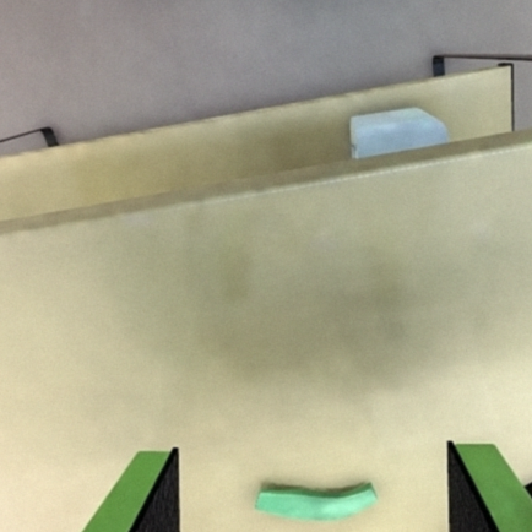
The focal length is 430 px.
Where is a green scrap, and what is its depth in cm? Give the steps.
Position in the image: (287, 505)
Edge pixels: (256, 508), (377, 499)
Span in pixels = √((377 - 256)² + (508 - 499)²) = 121 px
Physical span ≈ 3.8 cm
Depth = focal length · physical span / span in pixels = 430 · 3.8 / 121 = 13.5 cm
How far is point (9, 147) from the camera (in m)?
0.442
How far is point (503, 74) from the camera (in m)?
0.265
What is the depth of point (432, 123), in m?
0.212
